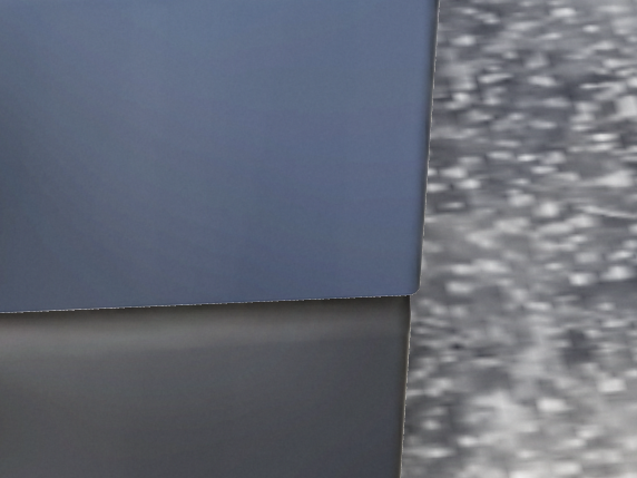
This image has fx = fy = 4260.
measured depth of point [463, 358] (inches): 23.6
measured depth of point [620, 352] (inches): 23.7
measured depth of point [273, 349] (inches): 21.9
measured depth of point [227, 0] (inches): 20.3
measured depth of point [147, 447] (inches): 22.2
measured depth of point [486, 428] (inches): 23.2
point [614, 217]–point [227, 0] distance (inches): 4.9
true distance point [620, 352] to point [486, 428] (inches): 1.0
